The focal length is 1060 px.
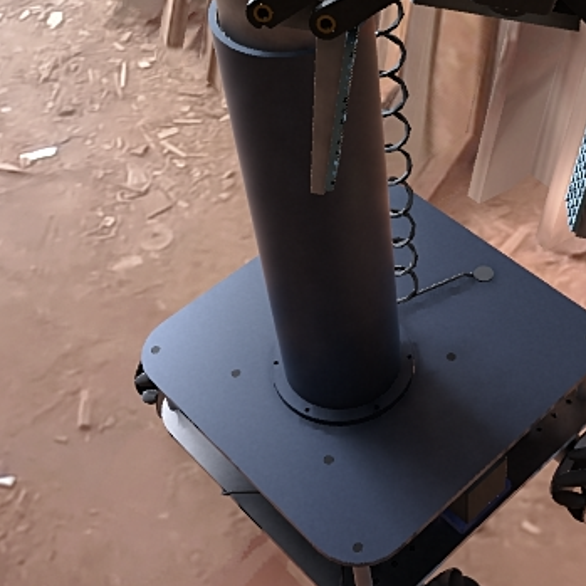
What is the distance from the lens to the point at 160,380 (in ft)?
4.74

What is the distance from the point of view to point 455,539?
1387mm

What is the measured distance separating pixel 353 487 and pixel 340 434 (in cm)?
7.9

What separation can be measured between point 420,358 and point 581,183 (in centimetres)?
106.0

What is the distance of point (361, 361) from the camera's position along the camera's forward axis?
51.00 inches

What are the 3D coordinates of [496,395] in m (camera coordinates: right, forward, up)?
(0.261, 1.361, -0.132)

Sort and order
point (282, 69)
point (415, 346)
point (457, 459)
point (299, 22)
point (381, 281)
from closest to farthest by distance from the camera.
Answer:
point (299, 22) < point (282, 69) < point (381, 281) < point (457, 459) < point (415, 346)

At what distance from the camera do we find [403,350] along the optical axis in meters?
1.41

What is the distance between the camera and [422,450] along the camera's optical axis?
1.32 metres

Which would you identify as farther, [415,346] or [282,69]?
[415,346]

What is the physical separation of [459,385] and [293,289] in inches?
12.10

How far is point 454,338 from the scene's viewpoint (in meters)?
1.43

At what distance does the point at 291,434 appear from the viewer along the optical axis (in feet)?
4.48

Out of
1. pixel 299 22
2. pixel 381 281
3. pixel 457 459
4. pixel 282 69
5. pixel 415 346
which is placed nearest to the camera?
pixel 299 22

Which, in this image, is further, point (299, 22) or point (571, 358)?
point (571, 358)

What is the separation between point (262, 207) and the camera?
1.12 m

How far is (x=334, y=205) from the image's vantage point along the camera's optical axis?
1086 mm

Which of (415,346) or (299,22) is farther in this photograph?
(415,346)

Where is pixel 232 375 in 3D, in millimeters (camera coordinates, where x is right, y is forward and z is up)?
(-80, 1435, -109)

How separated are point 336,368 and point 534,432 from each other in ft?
1.15

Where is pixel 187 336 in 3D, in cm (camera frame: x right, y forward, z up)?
(-14.6, 148.8, -6.0)

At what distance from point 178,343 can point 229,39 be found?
0.61 metres

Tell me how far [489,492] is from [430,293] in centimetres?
28.6
